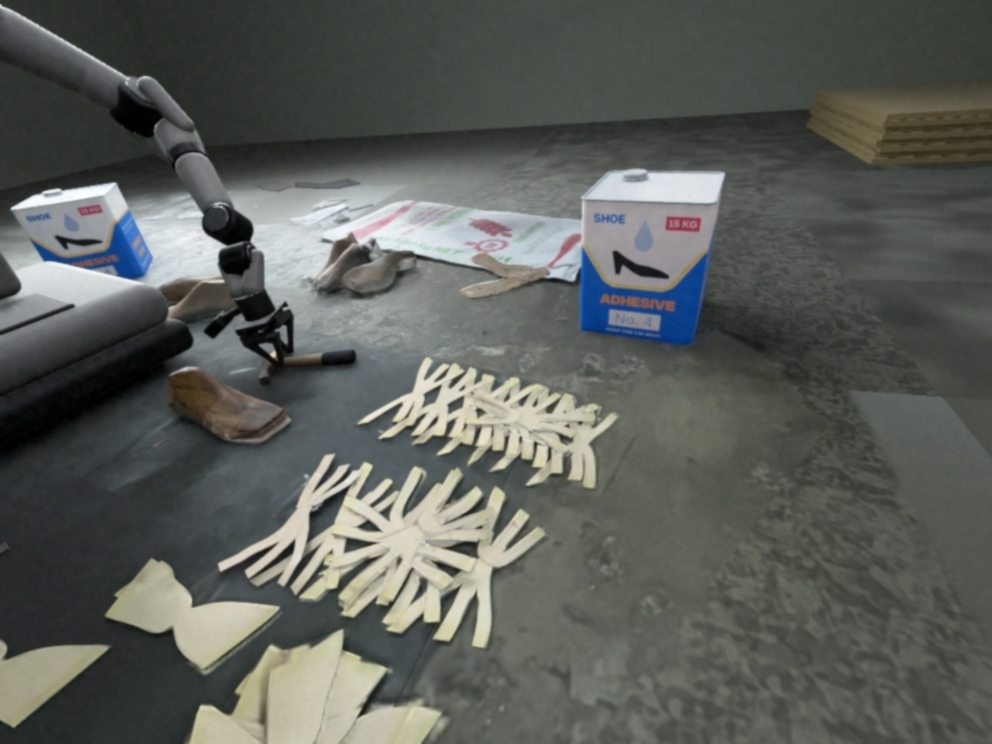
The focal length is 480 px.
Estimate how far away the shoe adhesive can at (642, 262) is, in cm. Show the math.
True size ~ 33.4 cm
Endpoints: (632, 337), (655, 171)
Size in the image = sqrt((655 - 632)**2 + (337 - 171)**2) = 168 px
Distance = focal length * true size / size in the image = 480 * 33.4 / 168 = 95.4 cm
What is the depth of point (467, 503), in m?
0.64
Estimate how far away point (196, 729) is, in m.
0.44
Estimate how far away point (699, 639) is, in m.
0.48
